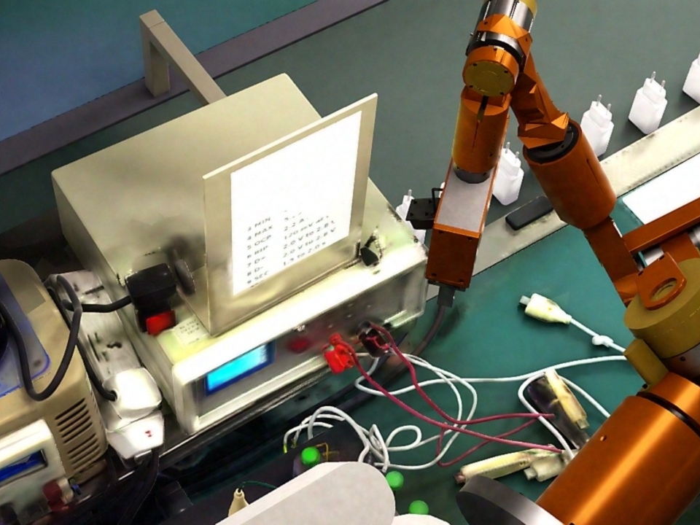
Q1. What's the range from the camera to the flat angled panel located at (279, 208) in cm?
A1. 123 centimetres.

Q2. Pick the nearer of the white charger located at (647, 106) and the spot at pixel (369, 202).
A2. The spot at pixel (369, 202).

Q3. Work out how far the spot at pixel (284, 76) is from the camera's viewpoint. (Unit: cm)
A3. 154 centimetres.

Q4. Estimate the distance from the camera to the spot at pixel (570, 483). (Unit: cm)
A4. 94 centimetres.

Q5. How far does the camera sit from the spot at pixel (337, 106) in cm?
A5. 185 centimetres.

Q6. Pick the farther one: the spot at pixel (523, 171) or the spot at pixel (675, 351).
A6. The spot at pixel (523, 171).

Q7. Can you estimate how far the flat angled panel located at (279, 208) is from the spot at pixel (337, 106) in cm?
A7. 64 centimetres.

